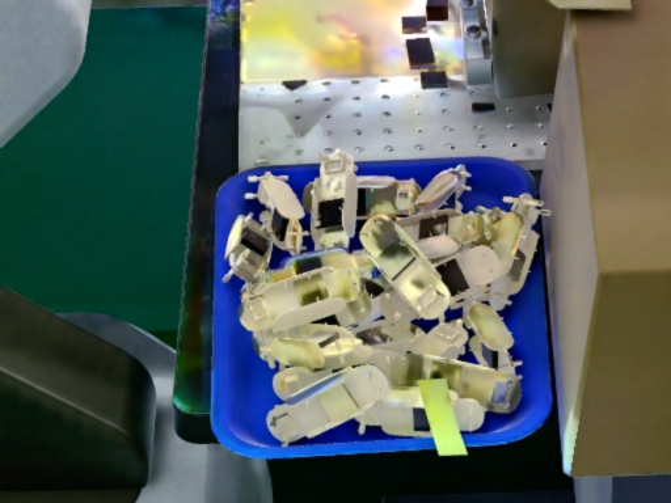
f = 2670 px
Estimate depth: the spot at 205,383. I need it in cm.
192 centimeters
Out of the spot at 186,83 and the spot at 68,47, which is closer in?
The spot at 68,47
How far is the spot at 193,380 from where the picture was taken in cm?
193 centimeters
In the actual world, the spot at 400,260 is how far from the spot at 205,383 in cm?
17 centimeters
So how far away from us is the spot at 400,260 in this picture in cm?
192 centimeters
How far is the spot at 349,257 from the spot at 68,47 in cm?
32 centimeters
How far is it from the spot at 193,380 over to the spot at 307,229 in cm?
19 centimeters
